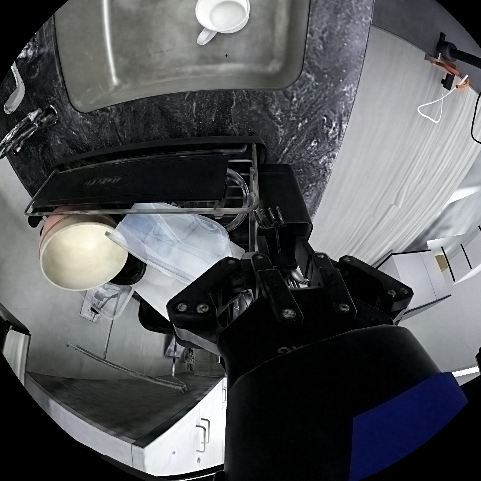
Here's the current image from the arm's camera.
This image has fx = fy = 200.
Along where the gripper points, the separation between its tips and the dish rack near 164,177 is 2.0 inches.
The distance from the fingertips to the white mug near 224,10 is 15.9 inches.
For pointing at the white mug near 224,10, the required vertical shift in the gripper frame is up.
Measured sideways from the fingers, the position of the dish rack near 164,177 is 4.8 inches left.
